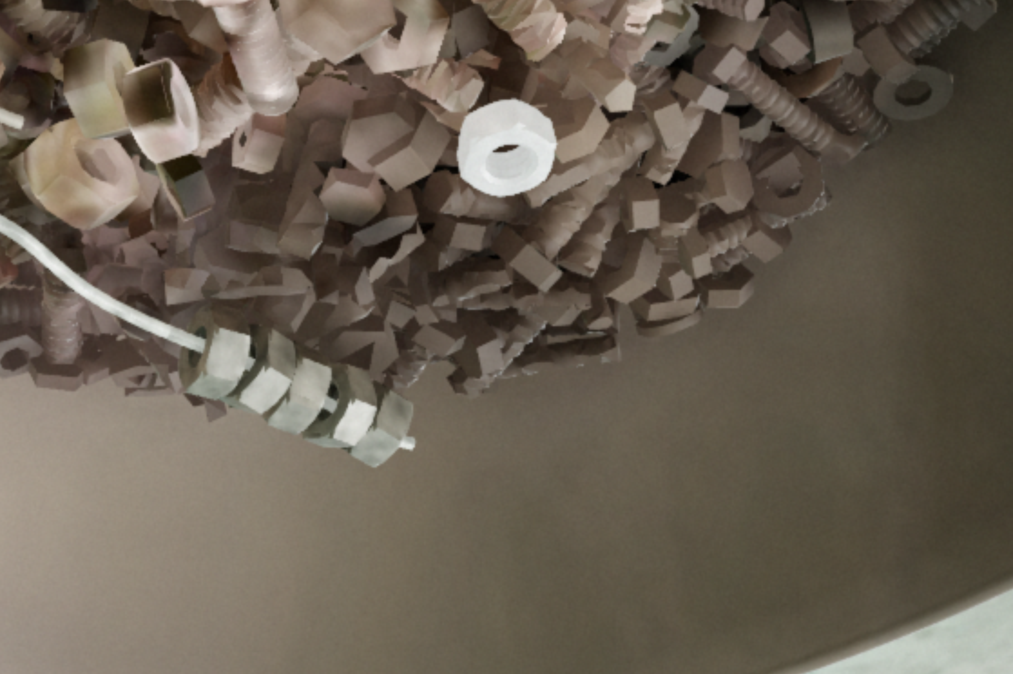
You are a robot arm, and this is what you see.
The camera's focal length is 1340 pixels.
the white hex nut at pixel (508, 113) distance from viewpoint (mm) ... 193
